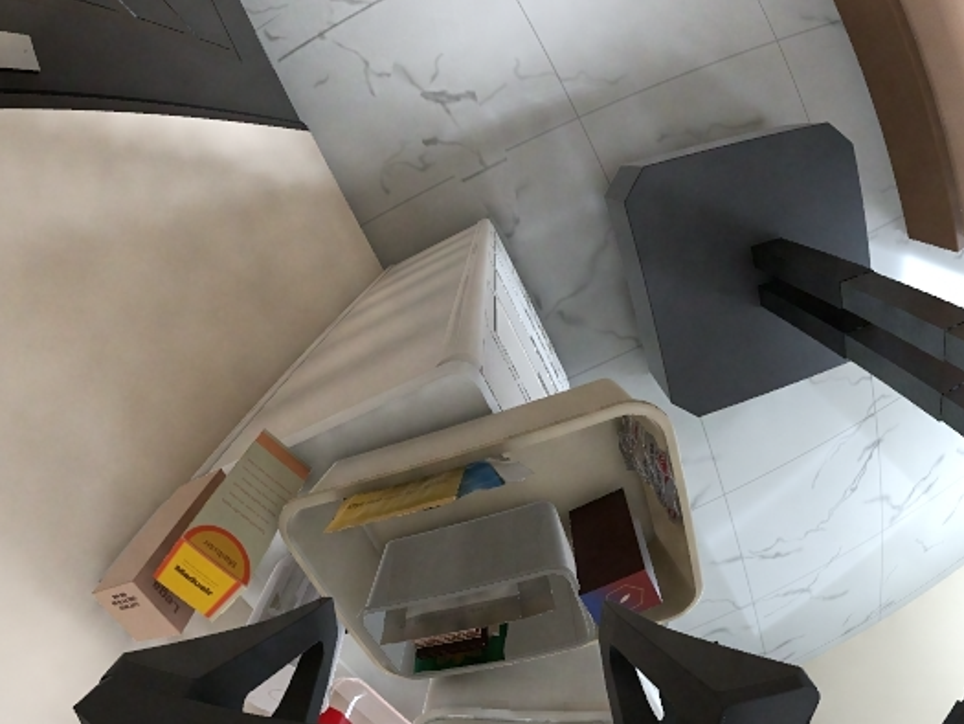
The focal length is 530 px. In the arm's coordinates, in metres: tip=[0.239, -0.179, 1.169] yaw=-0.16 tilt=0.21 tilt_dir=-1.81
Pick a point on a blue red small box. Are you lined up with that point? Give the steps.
Blue red small box: at (597, 555)
Going straight down, the gripper lands at: (491, 214)
Error right in the picture ≈ 0.074 m
Error up in the picture ≈ -0.112 m
Picture right, in the arm's axes = (cos(yaw), sin(yaw)) = (cos(-0.16), sin(-0.16)) = (0.987, -0.159)
Picture up, in the arm's axes = (-sin(yaw), cos(yaw)) = (0.159, 0.987)
Move = error right · picture right + error up · picture up = 0.074 · (0.987, -0.159) + (-0.112) · (0.159, 0.987) = (0.055, -0.122) m
Target = tip + move = (0.239, -0.179) + (0.055, -0.122) = (0.294, -0.301) m
Distance to move = √(0.055² + (-0.122)²) = 0.134 m
Lined up (within 0.02 m)? 0.134 ≥ 0.02, so no
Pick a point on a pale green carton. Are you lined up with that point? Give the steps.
Pale green carton: at (234, 531)
Going straight down, the gripper lands at: (491, 214)
Error right in the picture ≈ -0.143 m
Error up in the picture ≈ -0.070 m
Picture right, in the arm's axes = (cos(yaw), sin(yaw)) = (cos(-0.16), sin(-0.16)) = (0.987, -0.159)
Picture up, in the arm's axes = (-sin(yaw), cos(yaw)) = (0.159, 0.987)
Move = error right · picture right + error up · picture up = -0.143 · (0.987, -0.159) + (-0.070) · (0.159, 0.987) = (-0.152, -0.046) m
Target = tip + move = (0.239, -0.179) + (-0.152, -0.046) = (0.087, -0.225) m
Distance to move = √((-0.152)² + (-0.046)²) = 0.159 m
Lined up (within 0.02 m)? 0.159 ≥ 0.02, so no
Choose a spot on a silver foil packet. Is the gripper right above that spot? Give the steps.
Silver foil packet: at (658, 478)
Going straight down, the gripper lands at: (491, 214)
Error right in the picture ≈ 0.105 m
Error up in the picture ≈ -0.052 m
Picture right, in the arm's axes = (cos(yaw), sin(yaw)) = (cos(-0.16), sin(-0.16)) = (0.987, -0.159)
Picture up, in the arm's axes = (-sin(yaw), cos(yaw)) = (0.159, 0.987)
Move = error right · picture right + error up · picture up = 0.105 · (0.987, -0.159) + (-0.052) · (0.159, 0.987) = (0.095, -0.068) m
Target = tip + move = (0.239, -0.179) + (0.095, -0.068) = (0.334, -0.247) m
Distance to move = √(0.095² + (-0.068)²) = 0.117 m
Lined up (within 0.02 m)? 0.117 ≥ 0.02, so no
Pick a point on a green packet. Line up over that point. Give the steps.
Green packet: at (494, 653)
Going straight down, the gripper lands at: (491, 214)
Error right in the picture ≈ 0.009 m
Error up in the picture ≈ -0.187 m
Picture right, in the arm's axes = (cos(yaw), sin(yaw)) = (cos(-0.16), sin(-0.16)) = (0.987, -0.159)
Picture up, in the arm's axes = (-sin(yaw), cos(yaw)) = (0.159, 0.987)
Move = error right · picture right + error up · picture up = 0.009 · (0.987, -0.159) + (-0.187) · (0.159, 0.987) = (-0.021, -0.186) m
Target = tip + move = (0.239, -0.179) + (-0.021, -0.186) = (0.218, -0.365) m
Distance to move = √((-0.021)² + (-0.186)²) = 0.187 m
Lined up before moving (within 0.02 m)? 0.187 ≥ 0.02, so no
